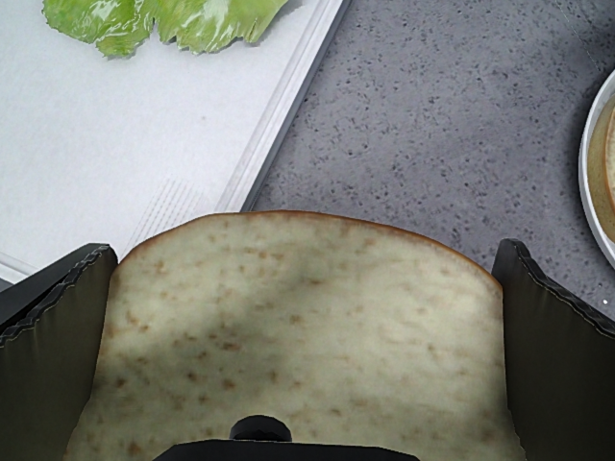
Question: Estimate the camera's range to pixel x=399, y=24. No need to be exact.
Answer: 32 cm

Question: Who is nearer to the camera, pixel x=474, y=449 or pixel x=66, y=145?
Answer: pixel x=474, y=449

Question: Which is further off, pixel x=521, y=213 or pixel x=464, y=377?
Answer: pixel x=521, y=213

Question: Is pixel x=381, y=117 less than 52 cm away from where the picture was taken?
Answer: yes

